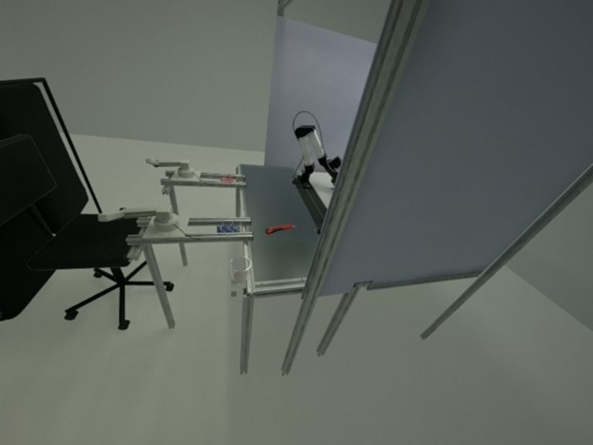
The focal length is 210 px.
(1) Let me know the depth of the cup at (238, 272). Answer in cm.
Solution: Approx. 72.7 cm
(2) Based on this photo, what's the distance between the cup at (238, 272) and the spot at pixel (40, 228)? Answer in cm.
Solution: Approx. 115.1 cm
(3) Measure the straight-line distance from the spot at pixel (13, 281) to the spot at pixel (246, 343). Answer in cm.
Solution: Approx. 125.5 cm
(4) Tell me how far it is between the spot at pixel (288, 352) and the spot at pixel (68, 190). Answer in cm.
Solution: Approx. 179.1 cm
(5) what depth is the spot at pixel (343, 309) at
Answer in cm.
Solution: Approx. 103.3 cm
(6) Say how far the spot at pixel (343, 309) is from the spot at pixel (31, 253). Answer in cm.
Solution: Approx. 173.9 cm
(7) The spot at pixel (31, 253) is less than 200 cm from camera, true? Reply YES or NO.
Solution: YES
